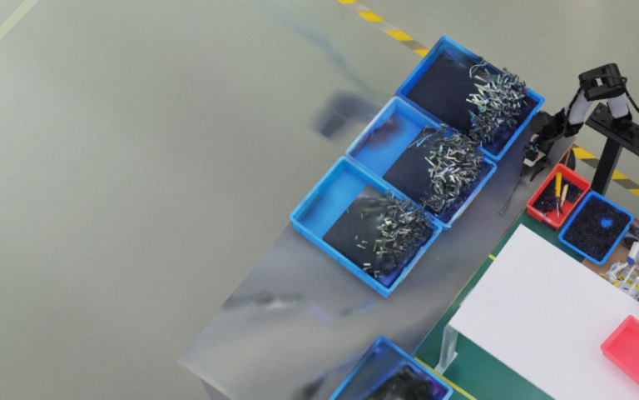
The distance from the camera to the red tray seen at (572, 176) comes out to 4.38 m.
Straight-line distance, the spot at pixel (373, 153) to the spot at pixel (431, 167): 0.29 m.
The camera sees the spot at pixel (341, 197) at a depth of 4.44 m.
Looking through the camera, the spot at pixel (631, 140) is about 4.46 m away.
